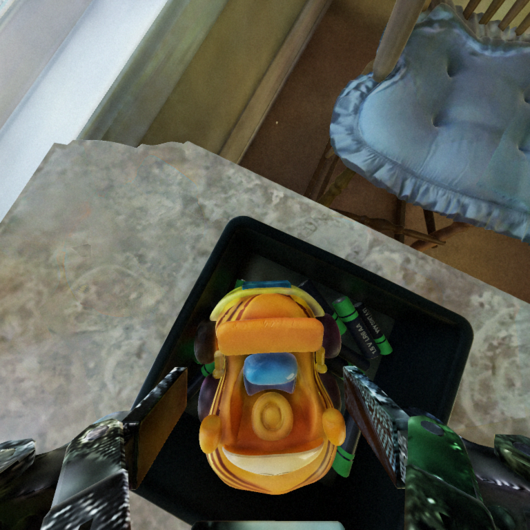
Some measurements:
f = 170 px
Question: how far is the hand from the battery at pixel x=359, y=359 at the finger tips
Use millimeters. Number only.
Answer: 80

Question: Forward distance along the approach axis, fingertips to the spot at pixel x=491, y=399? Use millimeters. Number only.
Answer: 48

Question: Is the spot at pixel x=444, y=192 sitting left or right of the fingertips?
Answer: right

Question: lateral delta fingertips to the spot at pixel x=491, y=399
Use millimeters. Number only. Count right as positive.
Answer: 197

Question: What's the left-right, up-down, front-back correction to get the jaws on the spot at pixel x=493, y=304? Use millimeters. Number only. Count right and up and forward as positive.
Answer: 212, 36, 50

